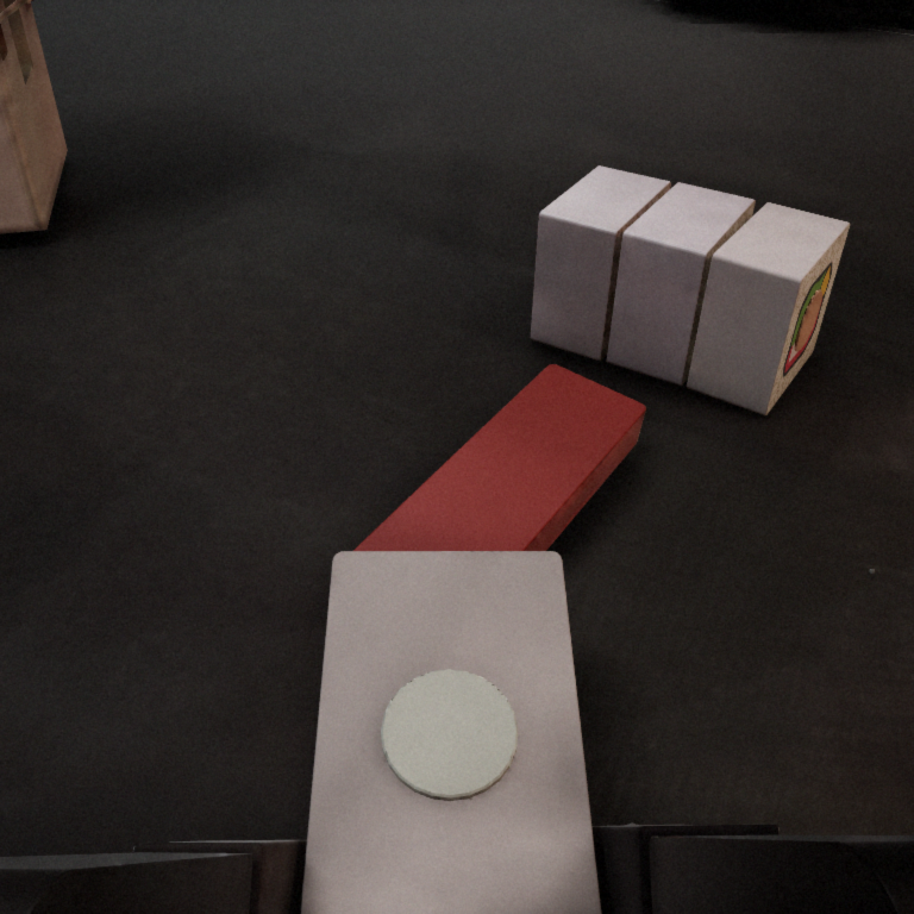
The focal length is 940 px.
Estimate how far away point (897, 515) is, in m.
0.201
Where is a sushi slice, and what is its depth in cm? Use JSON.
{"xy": [733, 343], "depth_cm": 22.2}
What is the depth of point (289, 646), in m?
0.171
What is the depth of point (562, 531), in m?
0.191
